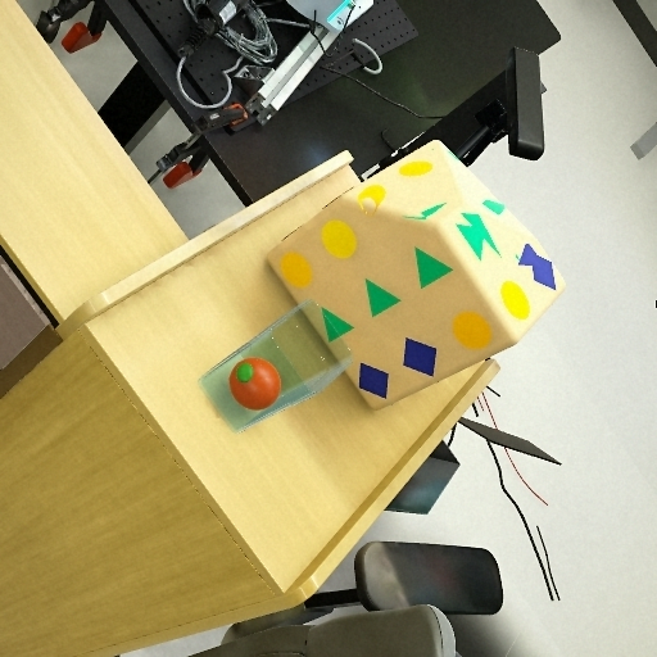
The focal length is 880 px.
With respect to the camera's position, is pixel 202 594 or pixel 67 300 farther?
pixel 202 594

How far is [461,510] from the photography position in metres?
2.32

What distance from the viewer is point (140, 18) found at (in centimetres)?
126.5

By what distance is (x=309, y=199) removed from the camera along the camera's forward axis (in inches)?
34.55

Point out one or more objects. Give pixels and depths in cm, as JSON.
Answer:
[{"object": "dark grey slab", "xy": [495, 439], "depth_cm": 159.7}, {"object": "grey cable", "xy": [247, 51], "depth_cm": 133.6}]

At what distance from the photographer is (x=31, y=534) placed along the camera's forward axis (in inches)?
34.52

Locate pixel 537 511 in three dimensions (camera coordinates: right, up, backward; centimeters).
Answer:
(59.3, -52.0, -251.1)

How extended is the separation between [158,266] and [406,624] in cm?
41.0

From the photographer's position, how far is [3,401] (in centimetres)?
78.5

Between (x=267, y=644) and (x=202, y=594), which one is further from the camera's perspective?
(x=267, y=644)

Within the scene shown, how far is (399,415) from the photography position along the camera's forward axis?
840mm

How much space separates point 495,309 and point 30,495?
47.4cm

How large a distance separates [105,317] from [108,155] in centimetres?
16.9

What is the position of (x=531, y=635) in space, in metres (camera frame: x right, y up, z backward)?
(0.530, -0.801, -2.302)

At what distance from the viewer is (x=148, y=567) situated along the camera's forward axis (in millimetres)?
779

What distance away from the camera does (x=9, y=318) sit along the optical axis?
70.4 cm

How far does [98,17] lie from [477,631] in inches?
65.07

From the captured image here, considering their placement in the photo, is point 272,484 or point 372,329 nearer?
point 272,484
